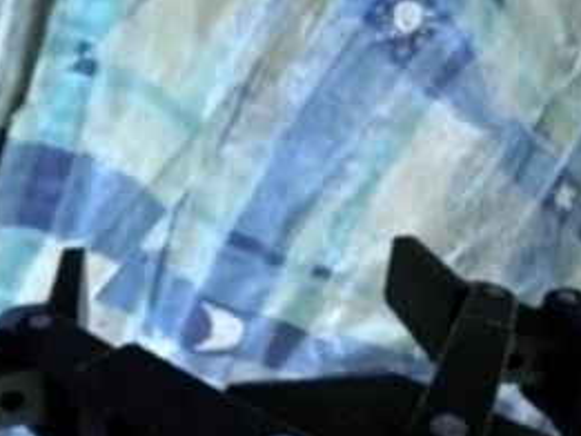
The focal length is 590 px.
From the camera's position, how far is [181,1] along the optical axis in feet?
1.307

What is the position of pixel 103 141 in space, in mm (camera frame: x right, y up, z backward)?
(-140, 58, -423)

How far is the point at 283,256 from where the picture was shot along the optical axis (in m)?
0.552

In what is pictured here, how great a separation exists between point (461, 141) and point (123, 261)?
358 millimetres

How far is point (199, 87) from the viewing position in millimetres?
442

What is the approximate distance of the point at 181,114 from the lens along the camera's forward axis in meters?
0.445

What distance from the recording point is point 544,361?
0.131m

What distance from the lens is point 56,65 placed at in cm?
38.2

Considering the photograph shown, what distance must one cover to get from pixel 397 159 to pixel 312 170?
94 mm

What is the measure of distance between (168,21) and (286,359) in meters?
0.364

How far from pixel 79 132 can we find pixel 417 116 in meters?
0.314

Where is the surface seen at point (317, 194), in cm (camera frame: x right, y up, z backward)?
(2.4, 2.1, -53.7)

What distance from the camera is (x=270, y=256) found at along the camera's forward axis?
1.786ft

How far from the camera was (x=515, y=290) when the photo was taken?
705 millimetres

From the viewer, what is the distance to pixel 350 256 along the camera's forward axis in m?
0.592

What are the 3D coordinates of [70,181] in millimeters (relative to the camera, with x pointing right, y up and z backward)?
(-168, 28, -426)
